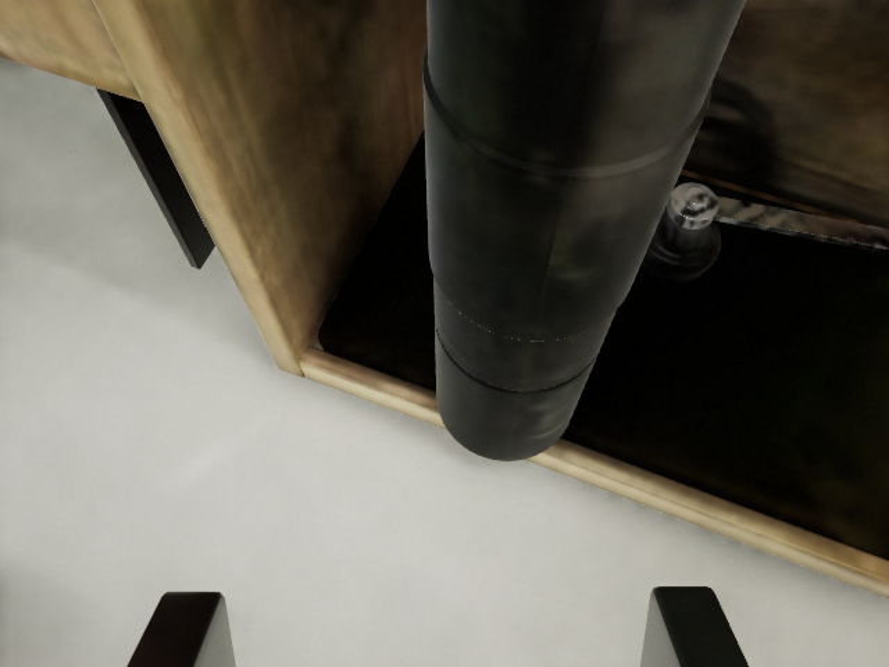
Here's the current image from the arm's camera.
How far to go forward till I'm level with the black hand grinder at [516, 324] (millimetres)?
Around 41 mm

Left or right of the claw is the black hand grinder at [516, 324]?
Right

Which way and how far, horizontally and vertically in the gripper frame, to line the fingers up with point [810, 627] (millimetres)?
93 mm to the right, 67 mm down

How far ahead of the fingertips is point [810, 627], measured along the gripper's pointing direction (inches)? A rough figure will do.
Around 3 in

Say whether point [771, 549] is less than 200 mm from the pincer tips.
Yep

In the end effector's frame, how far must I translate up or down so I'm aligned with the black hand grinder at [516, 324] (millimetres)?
27 mm up

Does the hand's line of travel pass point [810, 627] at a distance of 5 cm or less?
Nope

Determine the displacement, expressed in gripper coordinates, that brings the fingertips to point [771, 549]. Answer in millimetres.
85 mm to the right, 51 mm down, 78 mm forward

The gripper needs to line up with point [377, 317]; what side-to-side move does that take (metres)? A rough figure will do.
0.02 m to the left

